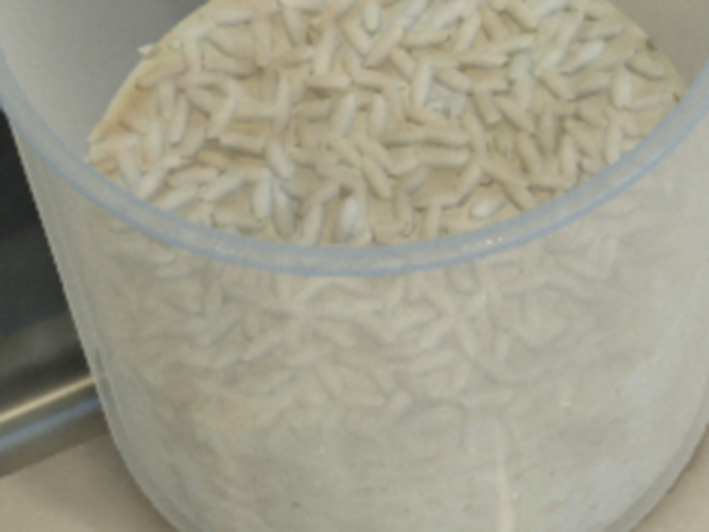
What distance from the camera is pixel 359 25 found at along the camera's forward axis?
18.26 inches

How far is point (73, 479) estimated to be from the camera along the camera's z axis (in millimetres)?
472

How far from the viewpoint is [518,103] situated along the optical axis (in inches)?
17.97

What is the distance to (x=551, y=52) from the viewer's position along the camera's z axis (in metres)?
0.459

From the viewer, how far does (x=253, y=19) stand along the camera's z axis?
46.5cm

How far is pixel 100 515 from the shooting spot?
18.48 inches
